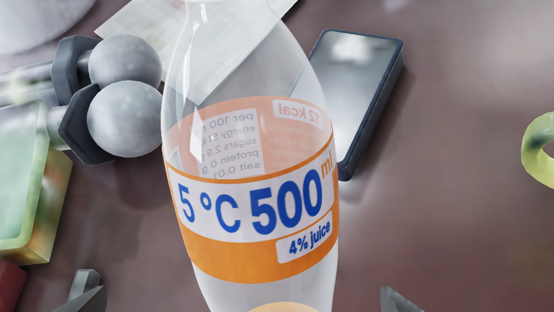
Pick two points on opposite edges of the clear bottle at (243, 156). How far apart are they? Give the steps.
Real size ≈ 6.2 cm
Edge pixels: (162, 156), (336, 156)
Size in the image = 336 − 162 = 174 px
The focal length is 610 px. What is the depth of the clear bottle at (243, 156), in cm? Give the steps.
Distance = focal length × real size / size in the image = 610 × 6.2 / 174 = 21.7 cm
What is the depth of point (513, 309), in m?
0.324
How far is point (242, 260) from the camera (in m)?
0.218
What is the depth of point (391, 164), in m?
0.394
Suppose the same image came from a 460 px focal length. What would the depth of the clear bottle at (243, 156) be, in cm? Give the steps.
Distance = focal length × real size / size in the image = 460 × 6.2 / 174 = 16.4 cm
